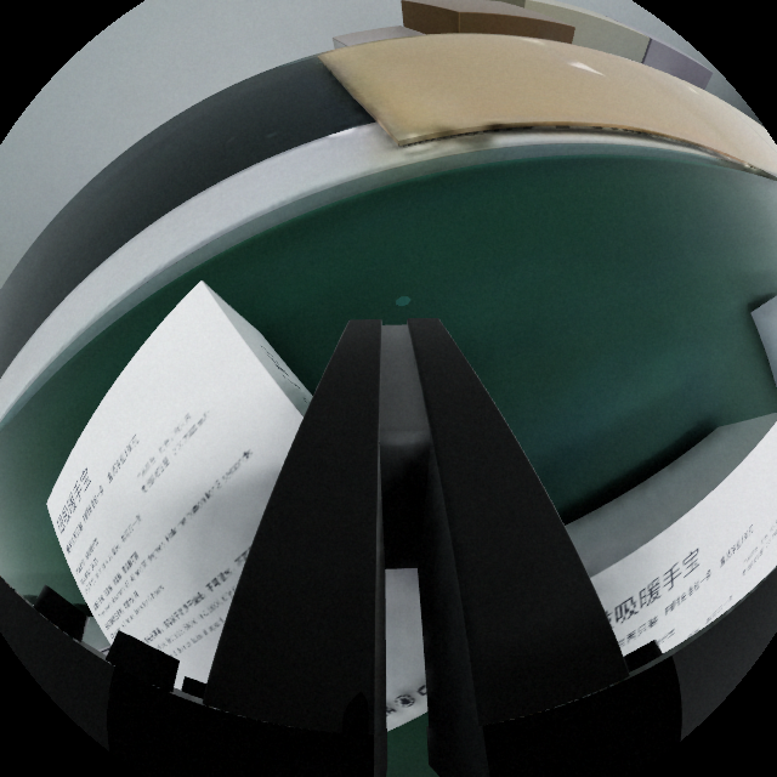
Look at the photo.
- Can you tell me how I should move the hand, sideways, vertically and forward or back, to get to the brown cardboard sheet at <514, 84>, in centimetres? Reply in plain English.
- Relative to the gripper's fingertips, the brown cardboard sheet is positioned 9.4 cm right, 16.1 cm up and 17.5 cm forward.
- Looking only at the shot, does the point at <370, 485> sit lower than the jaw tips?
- Yes.
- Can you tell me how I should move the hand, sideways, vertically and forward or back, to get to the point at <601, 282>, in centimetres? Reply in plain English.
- Relative to the gripper's fingertips, the point at <601, 282> is positioned 9.5 cm right, 1.9 cm up and 6.1 cm forward.
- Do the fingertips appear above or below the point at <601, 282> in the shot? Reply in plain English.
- In the shot, the fingertips are below the point at <601, 282>.
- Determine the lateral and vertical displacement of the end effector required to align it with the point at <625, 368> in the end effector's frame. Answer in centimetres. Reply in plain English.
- The sideways and vertical offset from the gripper's axis to the point at <625, 368> is 9.6 cm right and 1.1 cm down.
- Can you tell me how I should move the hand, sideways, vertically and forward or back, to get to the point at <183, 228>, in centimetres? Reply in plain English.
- Relative to the gripper's fingertips, the point at <183, 228> is positioned 11.4 cm left, 4.5 cm up and 10.2 cm forward.
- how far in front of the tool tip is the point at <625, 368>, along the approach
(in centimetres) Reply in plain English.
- The approach depth from the fingertips to the point at <625, 368> is about 3.3 cm.
